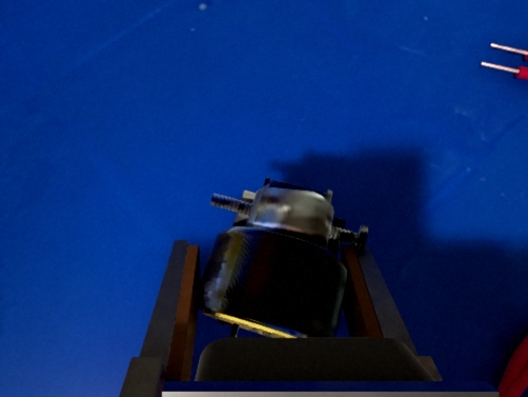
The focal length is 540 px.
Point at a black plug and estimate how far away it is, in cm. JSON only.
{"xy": [282, 247], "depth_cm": 12.9}
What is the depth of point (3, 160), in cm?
22.1
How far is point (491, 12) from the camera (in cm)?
24.6
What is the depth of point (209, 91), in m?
0.232
